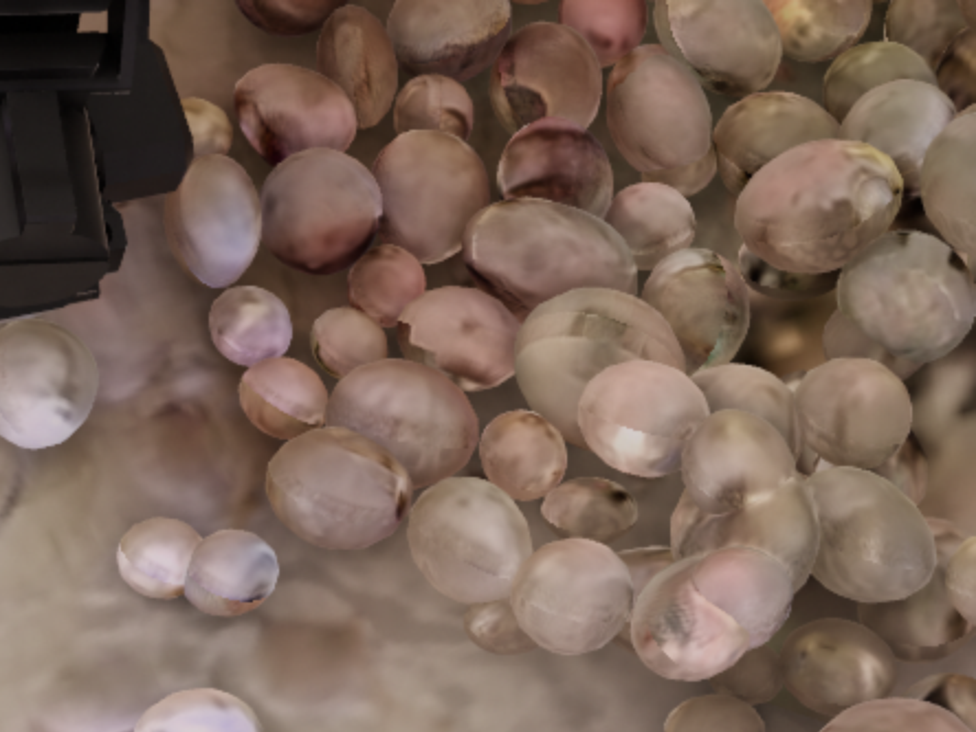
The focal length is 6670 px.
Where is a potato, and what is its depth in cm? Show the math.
Location: (295, 104)
Endpoints: (237, 122), (347, 98)
Span in the image = sqrt((347 - 237)^2 + (122 - 98)^2) = 113 px
Actual span: about 4.5 cm
Distance from the camera = focal length * actual span / span in the image = 6670 * 4.5 / 113 = 265.6 cm
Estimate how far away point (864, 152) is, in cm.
264.0
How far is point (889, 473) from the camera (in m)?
2.623
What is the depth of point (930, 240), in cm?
263.6
